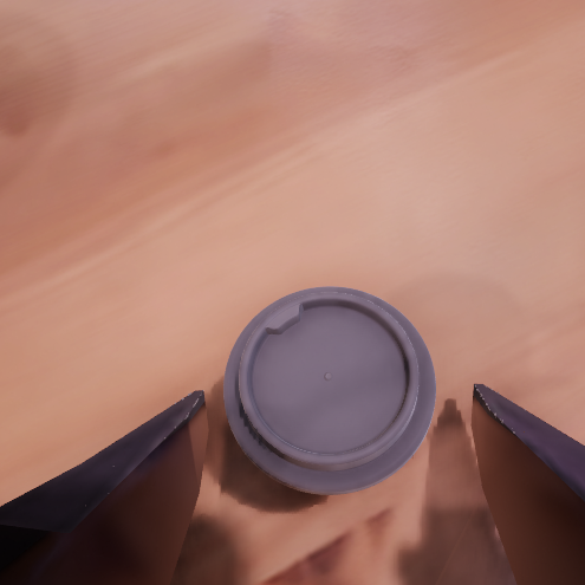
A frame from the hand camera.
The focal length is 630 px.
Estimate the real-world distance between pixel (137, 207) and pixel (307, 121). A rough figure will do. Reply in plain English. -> My estimate is 5 centimetres.
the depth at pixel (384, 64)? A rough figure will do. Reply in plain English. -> Estimated at 19 centimetres.
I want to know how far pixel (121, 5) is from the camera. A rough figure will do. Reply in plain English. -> The depth is 21 centimetres.
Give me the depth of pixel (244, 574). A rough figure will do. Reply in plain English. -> It's about 13 centimetres away.
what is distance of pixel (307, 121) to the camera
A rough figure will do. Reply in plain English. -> It's about 18 centimetres away.
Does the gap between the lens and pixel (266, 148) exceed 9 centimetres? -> yes
